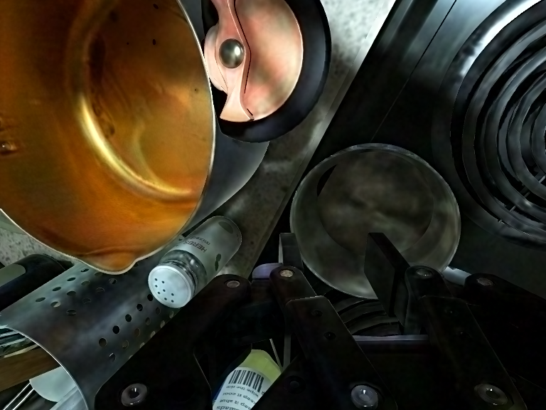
> Of the surface at 417,352 and the spice shaker at pixel 178,267, which is a longer way from the camera? Answer in a sentence.
I think the spice shaker at pixel 178,267.
> Is the surface at 303,0 at a shallower depth than the surface at 335,133?
yes
> In this picture, how far from the camera is the surface at 402,314? Tell me briefly.
Approximately 13 centimeters.
> Need depth of the surface at 544,98 from the camera. Tell me briefly.
24 centimeters from the camera.
> Please give distance of the spice shaker at pixel 178,267 from the surface at 303,0. Answer in a sentence.
It comes to 21 centimeters.
> What's the distance to the surface at 542,12 from the camera position? Answer in a sentence.
That's 22 centimeters.
> Distance of the surface at 485,2 from the lens? Tell me briefly.
About 22 centimeters.
